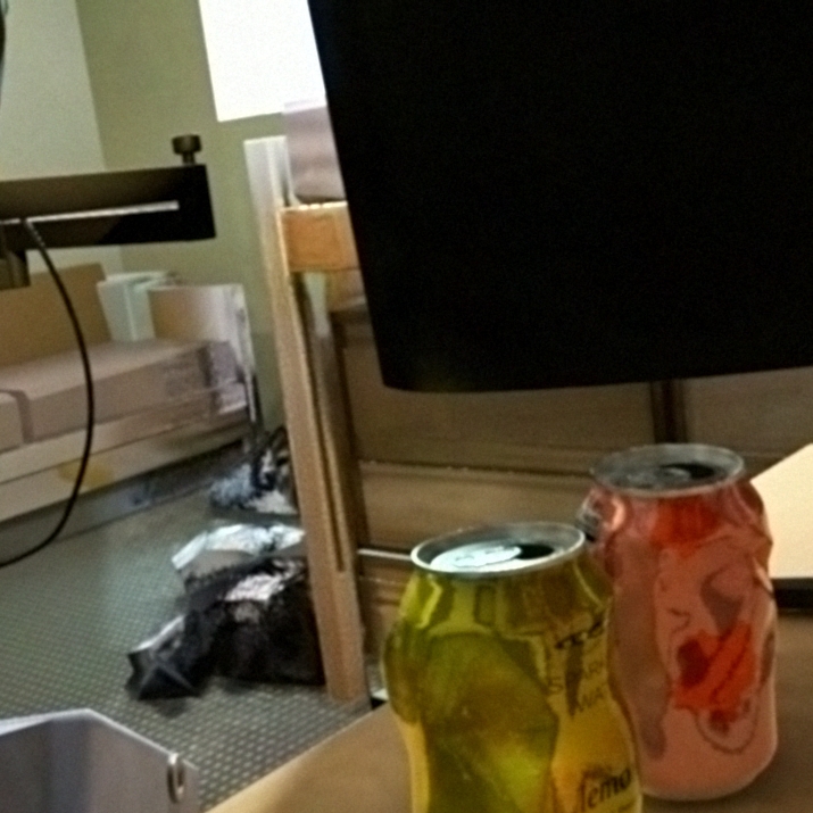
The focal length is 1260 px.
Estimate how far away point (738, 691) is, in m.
0.449
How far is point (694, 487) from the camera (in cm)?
43.7
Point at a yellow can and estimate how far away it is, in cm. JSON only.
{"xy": [489, 641], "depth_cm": 36.4}
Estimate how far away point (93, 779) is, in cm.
10.6
